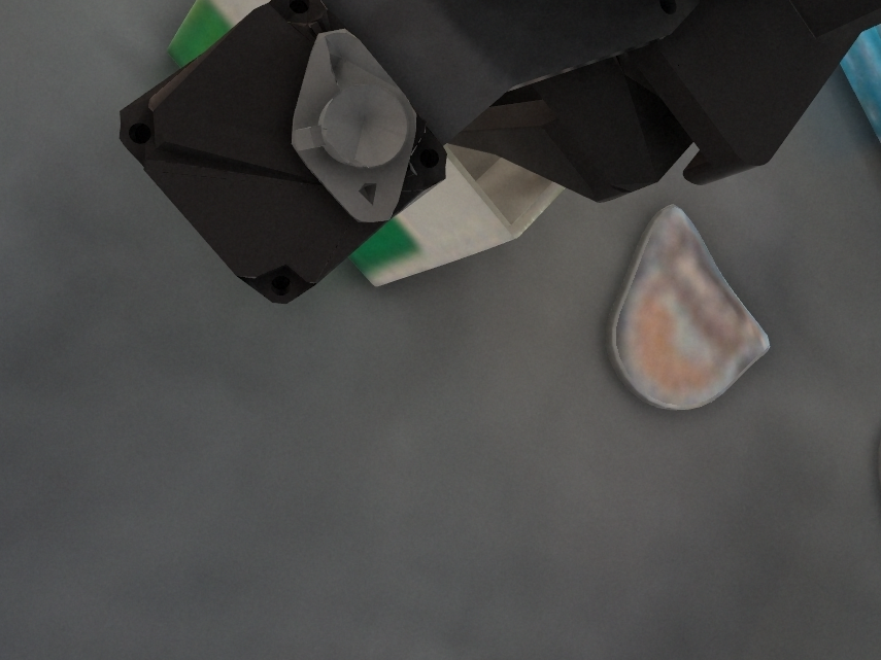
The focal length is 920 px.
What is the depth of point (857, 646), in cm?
33.2
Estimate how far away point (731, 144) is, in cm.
14.6
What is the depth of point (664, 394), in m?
0.302
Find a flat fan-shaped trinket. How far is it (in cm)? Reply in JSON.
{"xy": [664, 312], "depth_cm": 30.9}
